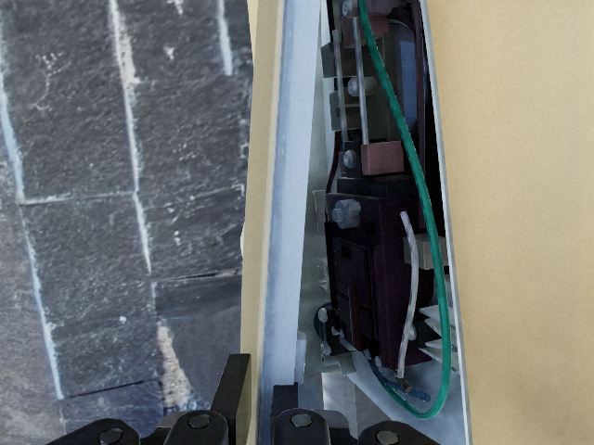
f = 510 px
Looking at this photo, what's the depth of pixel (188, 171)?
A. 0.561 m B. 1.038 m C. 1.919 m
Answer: A
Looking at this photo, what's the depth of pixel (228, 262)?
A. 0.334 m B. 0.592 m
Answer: B
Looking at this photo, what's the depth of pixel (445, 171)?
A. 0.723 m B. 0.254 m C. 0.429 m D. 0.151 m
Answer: D
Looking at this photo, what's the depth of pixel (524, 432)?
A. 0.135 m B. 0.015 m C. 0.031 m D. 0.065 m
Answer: A
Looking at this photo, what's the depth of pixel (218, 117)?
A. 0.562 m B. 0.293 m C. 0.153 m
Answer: A
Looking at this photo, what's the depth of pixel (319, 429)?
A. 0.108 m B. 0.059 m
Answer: A
